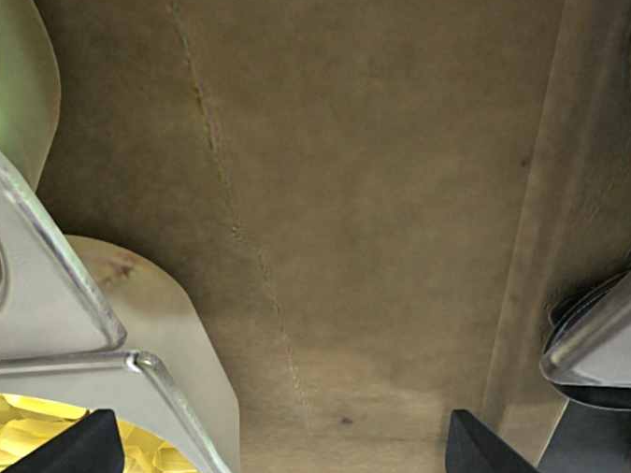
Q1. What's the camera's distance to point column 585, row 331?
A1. 0.129 meters.

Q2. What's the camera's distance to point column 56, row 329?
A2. 0.175 meters.

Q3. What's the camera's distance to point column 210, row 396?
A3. 0.301 meters.

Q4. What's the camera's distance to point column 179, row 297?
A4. 0.280 meters.

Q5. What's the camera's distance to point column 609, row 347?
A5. 0.131 meters.

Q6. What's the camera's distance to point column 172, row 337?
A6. 0.260 meters.

